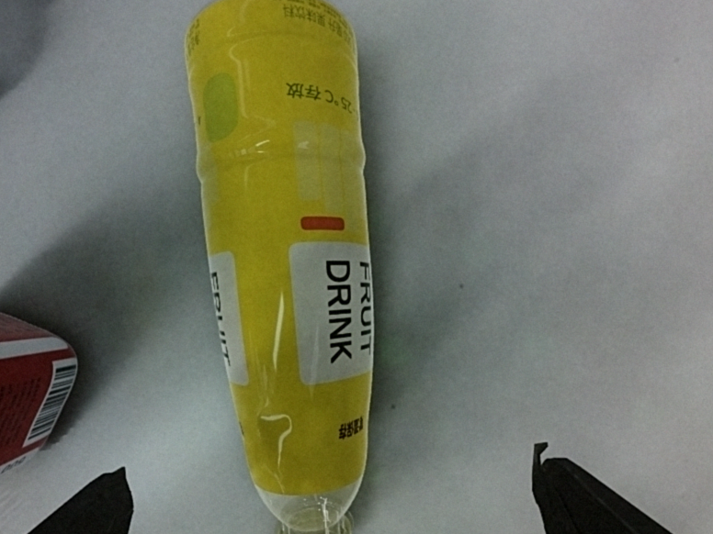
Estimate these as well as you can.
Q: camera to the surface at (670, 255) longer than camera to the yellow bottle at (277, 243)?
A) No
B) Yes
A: B)
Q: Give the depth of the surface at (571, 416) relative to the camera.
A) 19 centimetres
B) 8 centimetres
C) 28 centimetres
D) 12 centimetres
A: A)
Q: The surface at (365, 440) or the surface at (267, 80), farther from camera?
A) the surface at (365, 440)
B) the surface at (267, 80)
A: A)
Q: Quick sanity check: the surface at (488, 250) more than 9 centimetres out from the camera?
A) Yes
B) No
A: A)
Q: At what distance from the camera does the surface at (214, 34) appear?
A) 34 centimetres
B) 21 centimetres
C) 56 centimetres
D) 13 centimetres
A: D)
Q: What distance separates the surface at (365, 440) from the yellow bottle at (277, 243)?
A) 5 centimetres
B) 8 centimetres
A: B)
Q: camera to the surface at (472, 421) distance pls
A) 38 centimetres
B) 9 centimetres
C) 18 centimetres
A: C)
